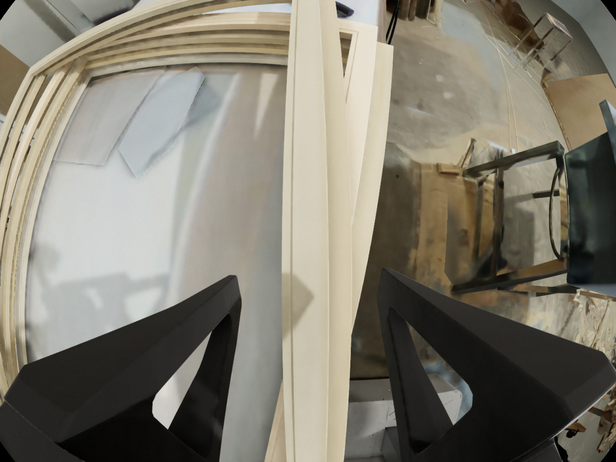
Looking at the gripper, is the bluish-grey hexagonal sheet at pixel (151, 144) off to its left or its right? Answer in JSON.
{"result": "left"}
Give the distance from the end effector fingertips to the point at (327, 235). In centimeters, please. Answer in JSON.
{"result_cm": 3.4}
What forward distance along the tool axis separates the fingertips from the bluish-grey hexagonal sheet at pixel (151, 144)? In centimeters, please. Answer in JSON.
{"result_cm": 16.3}
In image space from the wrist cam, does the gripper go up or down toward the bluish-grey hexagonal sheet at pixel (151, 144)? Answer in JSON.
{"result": "up"}
